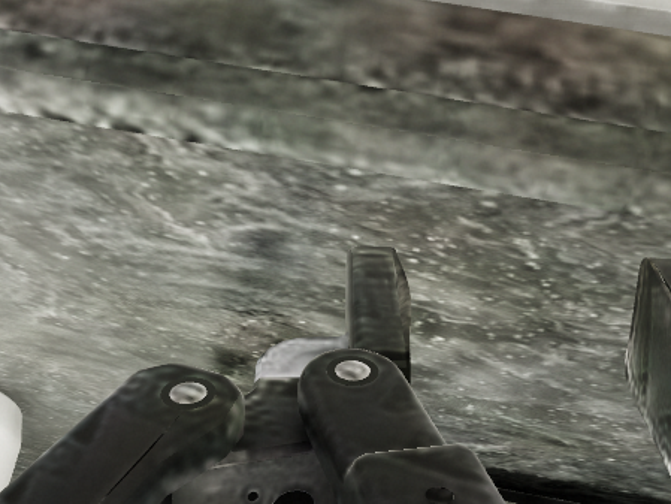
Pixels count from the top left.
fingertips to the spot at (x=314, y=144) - 0.065 m
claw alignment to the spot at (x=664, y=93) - 0.038 m right and 0.019 m up
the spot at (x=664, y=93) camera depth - 0.214 m
